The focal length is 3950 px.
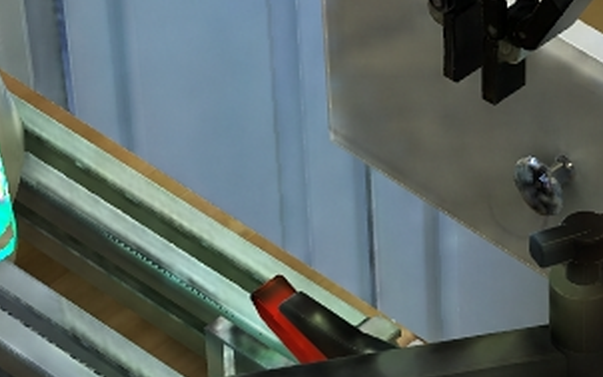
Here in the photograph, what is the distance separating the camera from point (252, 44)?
262.9 centimetres

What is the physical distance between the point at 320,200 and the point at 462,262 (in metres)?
0.135

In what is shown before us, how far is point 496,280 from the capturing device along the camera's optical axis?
2.554m

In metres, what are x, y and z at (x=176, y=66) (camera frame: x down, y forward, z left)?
(-0.084, 2.716, 0.086)

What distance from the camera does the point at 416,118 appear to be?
1.935 meters

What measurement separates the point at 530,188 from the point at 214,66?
2.800 ft

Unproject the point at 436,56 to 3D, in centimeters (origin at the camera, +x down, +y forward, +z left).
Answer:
(-6.3, 189.4, -6.5)

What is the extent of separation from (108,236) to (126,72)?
3.747ft

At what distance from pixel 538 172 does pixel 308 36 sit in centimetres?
74.8

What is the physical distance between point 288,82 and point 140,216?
96.3 cm

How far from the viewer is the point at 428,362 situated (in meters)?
1.346

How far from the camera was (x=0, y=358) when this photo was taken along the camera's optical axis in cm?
160.6

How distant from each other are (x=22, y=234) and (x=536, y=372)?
40.8cm

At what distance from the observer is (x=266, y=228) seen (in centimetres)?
273.5

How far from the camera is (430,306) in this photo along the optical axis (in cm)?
263.4

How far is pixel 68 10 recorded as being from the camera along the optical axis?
278.8 centimetres

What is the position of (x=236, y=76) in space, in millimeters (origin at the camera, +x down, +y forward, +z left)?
(-75, 2664, 44)

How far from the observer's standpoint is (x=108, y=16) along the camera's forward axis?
9.035 ft
